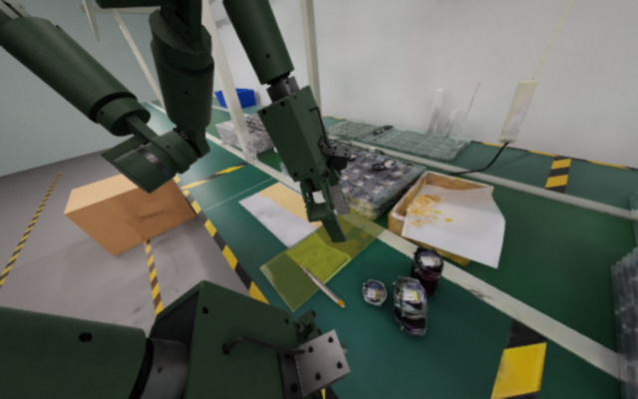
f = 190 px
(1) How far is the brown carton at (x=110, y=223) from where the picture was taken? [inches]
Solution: It's 57.0 inches away.
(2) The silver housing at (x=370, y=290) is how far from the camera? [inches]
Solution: Around 14.7 inches.
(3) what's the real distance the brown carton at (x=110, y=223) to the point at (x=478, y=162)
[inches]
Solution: They're about 91.1 inches apart.
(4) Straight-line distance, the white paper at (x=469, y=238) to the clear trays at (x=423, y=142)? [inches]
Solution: Just about 25.6 inches.
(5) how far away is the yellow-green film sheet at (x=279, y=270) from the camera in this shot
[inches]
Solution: Roughly 17.1 inches.
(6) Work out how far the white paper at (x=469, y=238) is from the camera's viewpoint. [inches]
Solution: Depth: 15.4 inches.
